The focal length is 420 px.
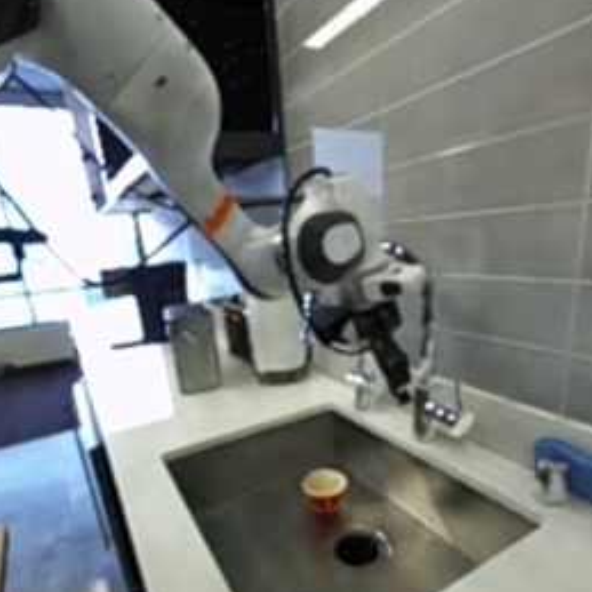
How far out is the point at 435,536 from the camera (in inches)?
27.61

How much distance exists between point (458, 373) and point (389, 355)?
0.23 m

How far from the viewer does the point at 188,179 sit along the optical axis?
0.51 meters

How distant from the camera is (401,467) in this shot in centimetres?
78.0

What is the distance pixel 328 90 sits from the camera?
41.73 inches

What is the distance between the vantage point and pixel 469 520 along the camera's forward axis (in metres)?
0.63

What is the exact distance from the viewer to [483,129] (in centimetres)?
69.9

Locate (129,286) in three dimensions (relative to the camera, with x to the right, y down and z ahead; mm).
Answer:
(-647, 43, 1768)

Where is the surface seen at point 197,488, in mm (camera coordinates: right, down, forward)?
(-202, 446, 848)

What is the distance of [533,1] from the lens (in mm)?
625

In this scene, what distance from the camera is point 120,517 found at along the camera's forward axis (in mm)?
1021

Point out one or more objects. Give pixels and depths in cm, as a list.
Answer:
- metal bin (202, 362): 114.3 cm
